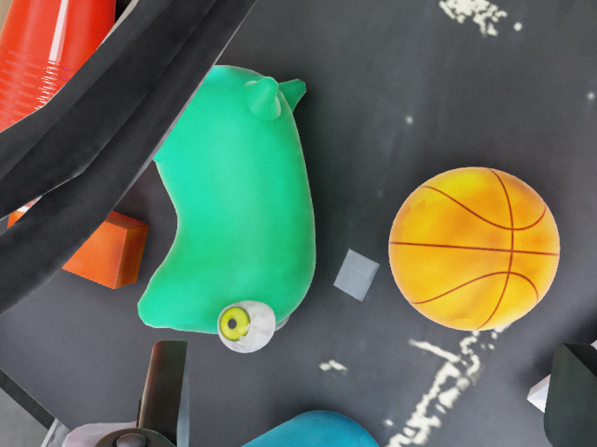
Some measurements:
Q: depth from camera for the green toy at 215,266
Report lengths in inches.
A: 12.6 inches or so.
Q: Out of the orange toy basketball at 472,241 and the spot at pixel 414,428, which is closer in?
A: The orange toy basketball at 472,241 is in front.
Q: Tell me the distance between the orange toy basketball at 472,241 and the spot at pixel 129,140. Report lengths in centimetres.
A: I'd say 21.9 centimetres.
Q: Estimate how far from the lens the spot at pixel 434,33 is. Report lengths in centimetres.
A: 33.6 centimetres or so.
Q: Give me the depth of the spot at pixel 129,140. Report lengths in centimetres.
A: I'd say 7.1 centimetres.
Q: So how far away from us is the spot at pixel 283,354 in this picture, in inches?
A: That's 15.1 inches.
